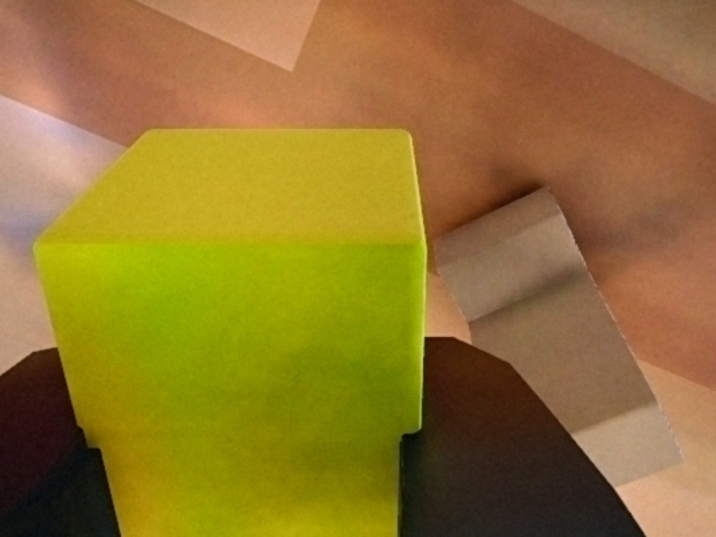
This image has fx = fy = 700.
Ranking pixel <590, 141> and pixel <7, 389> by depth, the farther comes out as pixel <590, 141>.
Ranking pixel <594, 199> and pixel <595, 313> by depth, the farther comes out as pixel <594, 199>.
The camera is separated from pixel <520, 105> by 14.3 cm.
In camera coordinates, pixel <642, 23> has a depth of 13.5 cm.
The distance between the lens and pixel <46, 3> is 13.7 cm.
